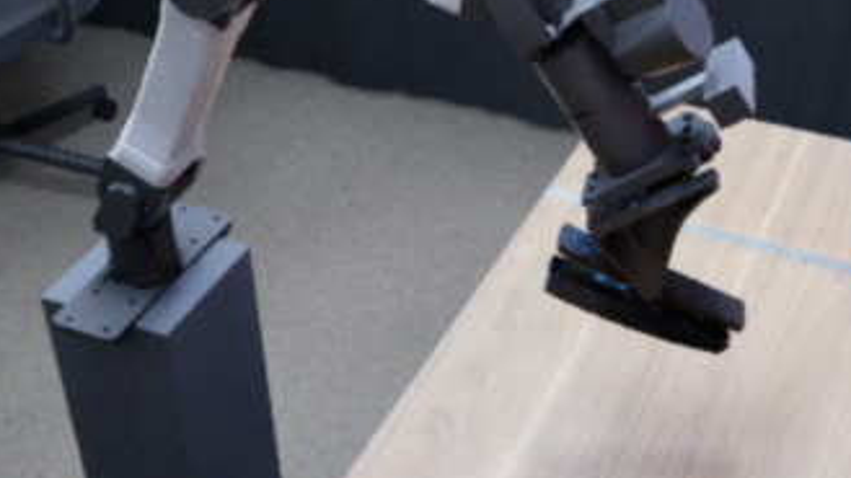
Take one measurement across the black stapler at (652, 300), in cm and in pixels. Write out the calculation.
Physical size ~ 14.8 cm
Opposite edges: (551, 256), (729, 334)
Apparent size = sqrt((729 - 551)**2 + (334 - 256)**2) = 194 px
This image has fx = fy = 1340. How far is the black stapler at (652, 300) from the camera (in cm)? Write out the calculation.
Depth = focal length * physical size / apparent size = 1340 * 14.8 / 194 = 102.2 cm
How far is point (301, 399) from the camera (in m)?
2.344
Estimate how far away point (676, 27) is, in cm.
88.6
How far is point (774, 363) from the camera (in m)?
1.149
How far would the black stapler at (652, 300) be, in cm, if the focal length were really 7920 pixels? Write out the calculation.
Depth = focal length * physical size / apparent size = 7920 * 14.8 / 194 = 604.2 cm
